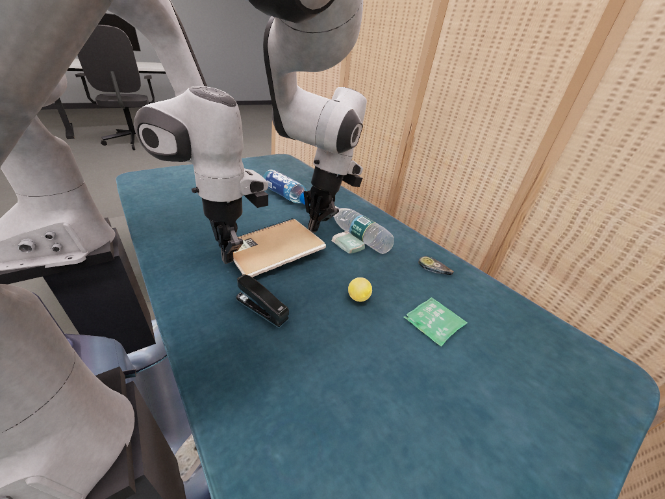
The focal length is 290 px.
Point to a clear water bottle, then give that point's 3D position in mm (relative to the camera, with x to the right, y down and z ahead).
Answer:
[384, 238], at (134, -29, 740)

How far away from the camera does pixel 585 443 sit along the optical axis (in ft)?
1.406

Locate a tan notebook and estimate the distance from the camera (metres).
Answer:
(295,235), 0.760 metres

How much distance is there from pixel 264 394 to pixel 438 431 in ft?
0.867

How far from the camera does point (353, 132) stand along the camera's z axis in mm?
577

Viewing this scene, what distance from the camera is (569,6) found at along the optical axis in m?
0.675

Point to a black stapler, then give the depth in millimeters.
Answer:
(249, 294), 557 millimeters

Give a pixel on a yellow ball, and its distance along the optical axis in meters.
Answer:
(363, 292), 0.596 meters

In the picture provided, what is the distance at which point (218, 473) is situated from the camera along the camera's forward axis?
0.360 m

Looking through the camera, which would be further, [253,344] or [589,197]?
[589,197]

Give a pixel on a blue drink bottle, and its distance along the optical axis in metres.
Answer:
(292, 186), 0.940 metres

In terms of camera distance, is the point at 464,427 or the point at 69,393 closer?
the point at 69,393

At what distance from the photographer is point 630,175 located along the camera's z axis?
0.649m

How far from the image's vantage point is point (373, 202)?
56.12 inches

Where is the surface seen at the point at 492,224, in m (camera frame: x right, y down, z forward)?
(0.533, -0.083, 0.964)

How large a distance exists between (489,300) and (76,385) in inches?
28.55

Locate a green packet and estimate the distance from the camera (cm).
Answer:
(425, 317), 59.6 cm

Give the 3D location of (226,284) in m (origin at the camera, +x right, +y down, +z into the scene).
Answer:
(-0.230, 0.077, 0.632)

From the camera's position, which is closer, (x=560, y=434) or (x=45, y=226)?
(x=560, y=434)

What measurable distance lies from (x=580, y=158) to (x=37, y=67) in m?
0.976

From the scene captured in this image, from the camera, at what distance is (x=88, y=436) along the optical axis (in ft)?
1.022

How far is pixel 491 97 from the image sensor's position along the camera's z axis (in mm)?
859

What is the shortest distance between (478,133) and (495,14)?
0.304m
